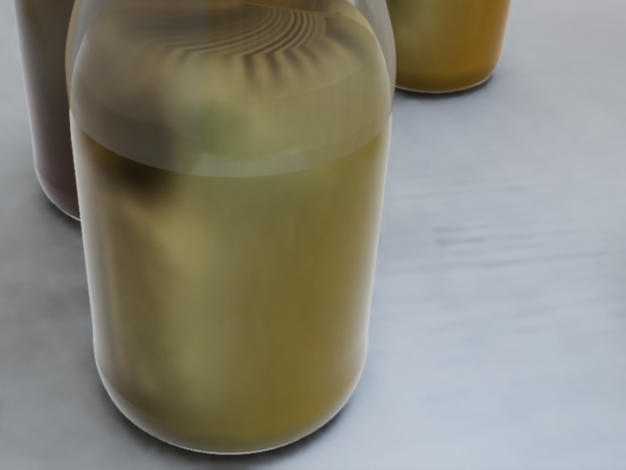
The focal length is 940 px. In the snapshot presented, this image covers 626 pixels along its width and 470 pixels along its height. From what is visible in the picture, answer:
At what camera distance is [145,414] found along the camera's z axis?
19.7 centimetres

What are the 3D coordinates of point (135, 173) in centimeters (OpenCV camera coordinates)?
(-3.0, -1.1, 16.1)

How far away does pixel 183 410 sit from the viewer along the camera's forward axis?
19.2cm

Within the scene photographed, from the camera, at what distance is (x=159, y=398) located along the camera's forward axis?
0.192m

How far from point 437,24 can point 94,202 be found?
18.3 cm

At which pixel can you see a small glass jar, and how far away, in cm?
(238, 239), 16.5 cm

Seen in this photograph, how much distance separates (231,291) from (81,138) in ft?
0.127

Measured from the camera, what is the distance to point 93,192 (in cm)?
17.2

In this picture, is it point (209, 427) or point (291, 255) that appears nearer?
point (291, 255)

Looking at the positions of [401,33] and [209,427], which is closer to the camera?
[209,427]

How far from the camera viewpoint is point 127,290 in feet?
0.588

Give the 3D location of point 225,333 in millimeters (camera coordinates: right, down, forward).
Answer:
(-17, 19, 178)

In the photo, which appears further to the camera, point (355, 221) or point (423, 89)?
point (423, 89)

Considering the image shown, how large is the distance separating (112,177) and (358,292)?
0.184 feet

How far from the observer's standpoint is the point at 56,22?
227 millimetres

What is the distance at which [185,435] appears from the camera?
196mm

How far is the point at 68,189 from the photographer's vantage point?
258mm

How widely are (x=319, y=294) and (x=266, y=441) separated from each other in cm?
3.8
